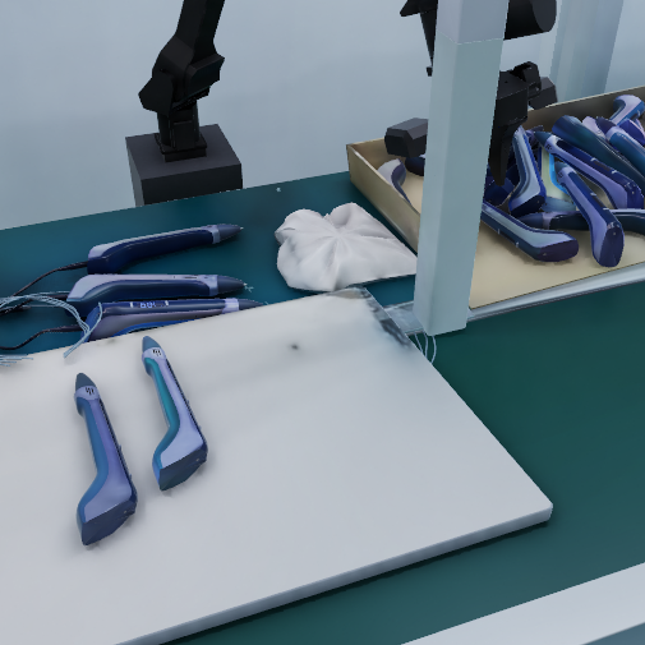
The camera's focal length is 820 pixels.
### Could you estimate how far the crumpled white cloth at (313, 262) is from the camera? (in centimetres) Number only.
88.5

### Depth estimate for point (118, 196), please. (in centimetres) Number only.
243.7

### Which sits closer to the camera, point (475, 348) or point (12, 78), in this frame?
point (475, 348)

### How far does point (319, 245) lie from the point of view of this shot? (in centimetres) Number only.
90.4

